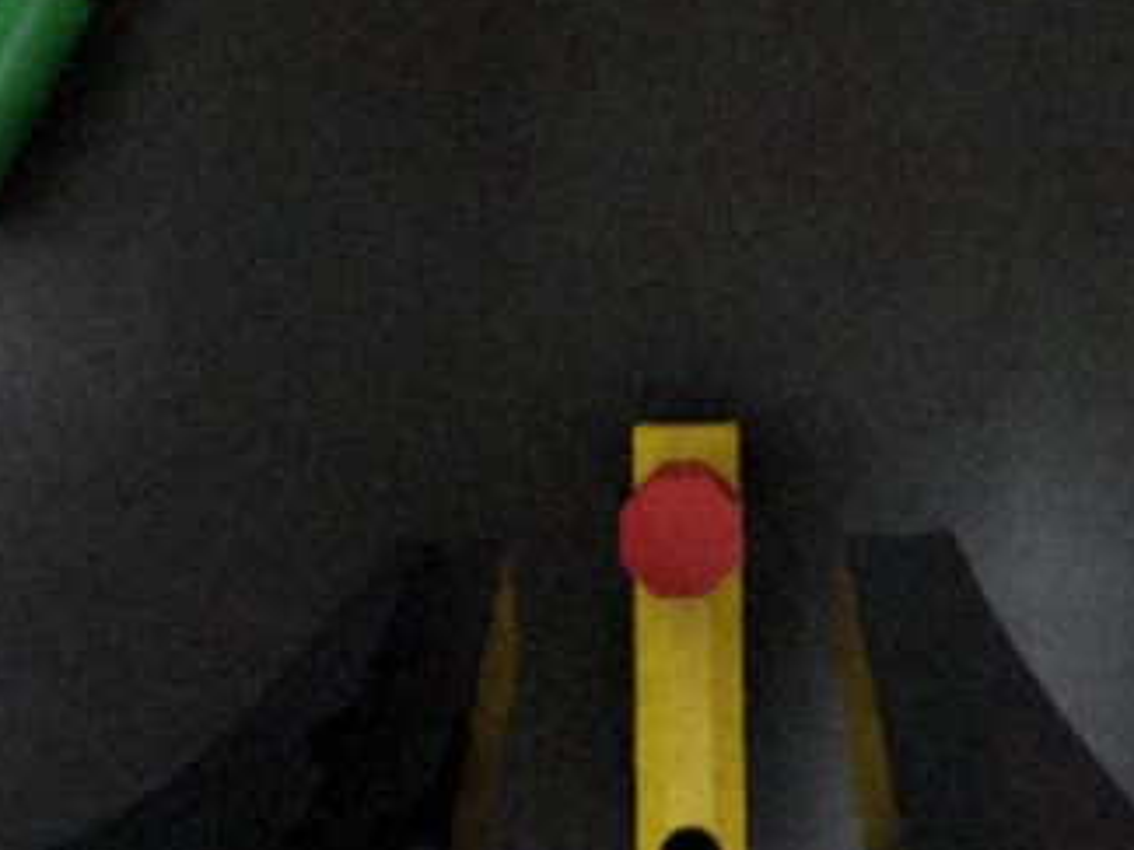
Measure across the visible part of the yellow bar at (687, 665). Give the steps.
Physical span ≈ 1.7 cm
Edge pixels: (637, 666), (741, 665)
Span in pixels = √((741 - 637)² + (666 - 665)²) = 104 px
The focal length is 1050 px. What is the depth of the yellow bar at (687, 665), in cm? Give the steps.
Depth = focal length × physical span / span in pixels = 1050 × 1.7 / 104 = 17.2 cm
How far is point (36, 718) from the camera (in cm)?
18.0
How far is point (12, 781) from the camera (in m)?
0.179
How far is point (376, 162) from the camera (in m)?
0.189
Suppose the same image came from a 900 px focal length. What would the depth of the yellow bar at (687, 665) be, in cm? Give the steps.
Depth = focal length × physical span / span in pixels = 900 × 1.7 / 104 = 14.7 cm
